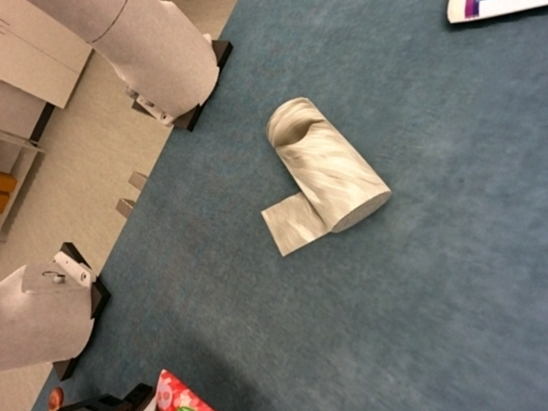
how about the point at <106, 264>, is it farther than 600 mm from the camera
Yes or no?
no

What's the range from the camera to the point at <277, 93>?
The camera sees the point at <277, 93> at a depth of 322 mm.

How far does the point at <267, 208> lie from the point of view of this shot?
The camera is separated from the point at <267, 208> by 284 mm.

